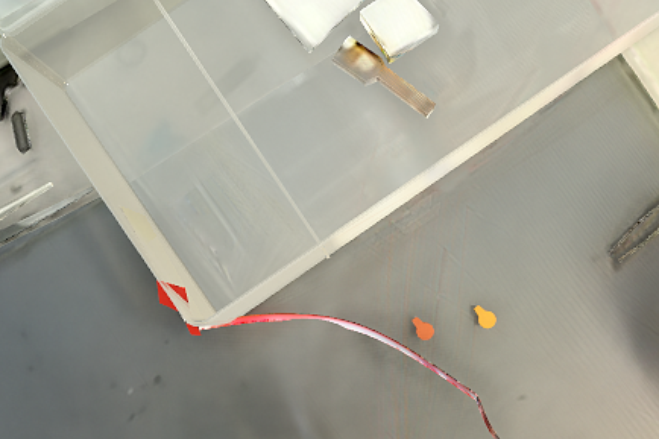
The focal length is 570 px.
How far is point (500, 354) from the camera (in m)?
0.187
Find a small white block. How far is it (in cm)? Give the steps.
Location: (400, 28)
Edges: (372, 39), (422, 5)
Span in pixels = √((422 - 372)² + (39 - 5)²) = 60 px
Physical span ≈ 1.9 cm
Distance = focal length · physical span / span in pixels = 570 · 1.9 / 60 = 18.1 cm
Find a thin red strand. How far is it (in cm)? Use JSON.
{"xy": [412, 354], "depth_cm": 17.0}
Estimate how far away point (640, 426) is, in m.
0.184
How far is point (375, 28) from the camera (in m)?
0.187
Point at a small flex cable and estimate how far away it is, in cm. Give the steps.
Location: (353, 56)
Edges: (339, 48), (431, 112)
Span in pixels = √((431 - 339)² + (112 - 48)²) = 112 px
Physical span ≈ 3.7 cm
Distance = focal length · physical span / span in pixels = 570 · 3.7 / 112 = 18.8 cm
